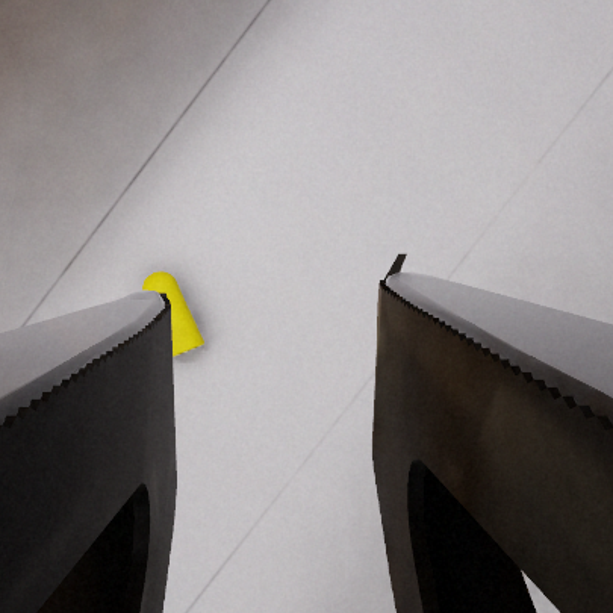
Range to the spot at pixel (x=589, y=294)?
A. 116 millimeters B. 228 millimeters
B. 228 millimeters
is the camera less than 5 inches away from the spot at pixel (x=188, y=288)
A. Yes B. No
B. No
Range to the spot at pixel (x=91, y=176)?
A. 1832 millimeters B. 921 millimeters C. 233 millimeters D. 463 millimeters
C. 233 millimeters
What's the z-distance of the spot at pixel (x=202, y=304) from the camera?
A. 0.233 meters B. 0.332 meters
A. 0.233 meters
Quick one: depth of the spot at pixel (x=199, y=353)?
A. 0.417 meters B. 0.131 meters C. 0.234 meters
C. 0.234 meters
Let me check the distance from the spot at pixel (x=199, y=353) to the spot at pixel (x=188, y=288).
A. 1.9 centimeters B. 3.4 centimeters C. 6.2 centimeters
A. 1.9 centimeters
